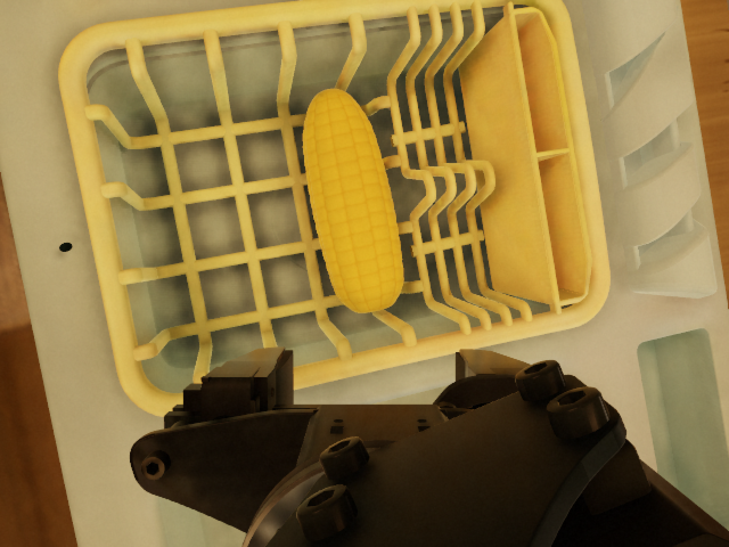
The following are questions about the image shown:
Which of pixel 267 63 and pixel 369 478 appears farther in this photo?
pixel 267 63

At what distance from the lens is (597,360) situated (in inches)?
9.41

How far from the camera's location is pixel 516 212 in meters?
0.240

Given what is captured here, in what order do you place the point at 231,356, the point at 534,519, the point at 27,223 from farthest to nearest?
the point at 231,356, the point at 27,223, the point at 534,519

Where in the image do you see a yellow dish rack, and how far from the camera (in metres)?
[542, 124], 0.239 metres

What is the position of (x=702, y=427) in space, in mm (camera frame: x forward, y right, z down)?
(263, 147, 67)

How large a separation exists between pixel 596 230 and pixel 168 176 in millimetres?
173

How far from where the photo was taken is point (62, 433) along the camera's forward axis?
20.2 centimetres

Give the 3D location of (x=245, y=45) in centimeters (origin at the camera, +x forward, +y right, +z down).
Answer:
(21.7, -4.3, -8.2)

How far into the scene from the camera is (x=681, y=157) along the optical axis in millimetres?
223

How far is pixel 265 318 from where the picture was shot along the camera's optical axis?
0.848ft

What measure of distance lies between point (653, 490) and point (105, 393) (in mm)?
191

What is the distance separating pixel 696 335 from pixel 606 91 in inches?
4.32

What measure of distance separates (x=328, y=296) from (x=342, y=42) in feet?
0.342

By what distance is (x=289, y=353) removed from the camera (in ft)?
0.588

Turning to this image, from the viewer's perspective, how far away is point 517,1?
0.744 ft

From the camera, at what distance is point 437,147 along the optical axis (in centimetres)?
26.0

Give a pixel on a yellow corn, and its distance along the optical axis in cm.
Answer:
(338, 172), 23.2 cm

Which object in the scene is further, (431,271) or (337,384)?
(431,271)
